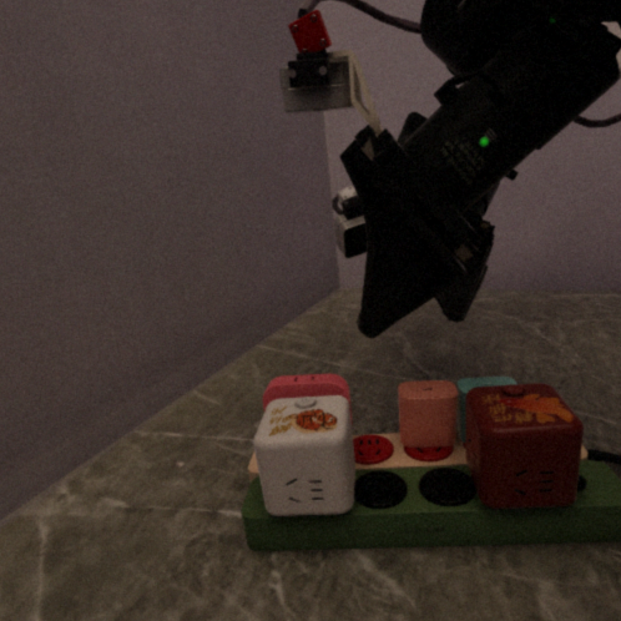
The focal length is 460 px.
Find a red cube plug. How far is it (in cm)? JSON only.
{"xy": [535, 452], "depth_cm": 26.2}
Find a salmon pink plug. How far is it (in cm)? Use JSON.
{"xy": [438, 402], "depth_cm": 33.2}
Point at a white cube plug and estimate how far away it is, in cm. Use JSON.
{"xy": [288, 468], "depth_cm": 27.7}
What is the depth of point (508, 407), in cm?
28.0
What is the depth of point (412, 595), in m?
0.269
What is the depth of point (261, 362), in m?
0.624
